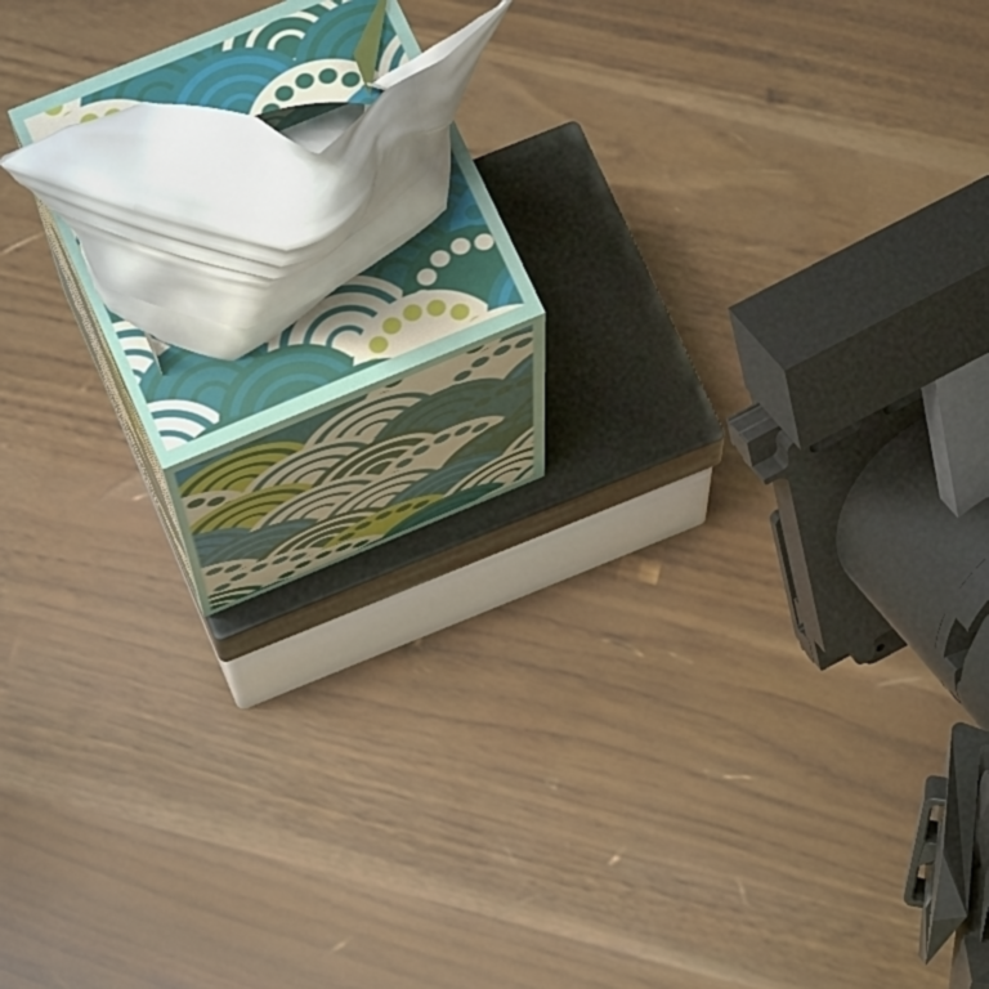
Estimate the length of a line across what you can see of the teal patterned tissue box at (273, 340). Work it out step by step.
Physical size ≈ 12.4 cm
Edge pixels: (113, 407), (512, 242)
Size in pixels = √((512 - 113)² + (407 - 242)²) = 432 px
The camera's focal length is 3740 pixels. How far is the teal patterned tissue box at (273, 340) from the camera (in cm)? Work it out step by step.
Distance from the camera = focal length · physical size / size in pixels = 3740 · 12.4 / 432 = 107.4 cm
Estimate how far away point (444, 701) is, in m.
1.173
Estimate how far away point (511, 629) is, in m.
1.181
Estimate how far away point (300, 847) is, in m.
1.158
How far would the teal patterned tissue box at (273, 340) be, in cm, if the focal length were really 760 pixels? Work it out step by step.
Distance from the camera = focal length · physical size / size in pixels = 760 · 12.4 / 432 = 21.8 cm
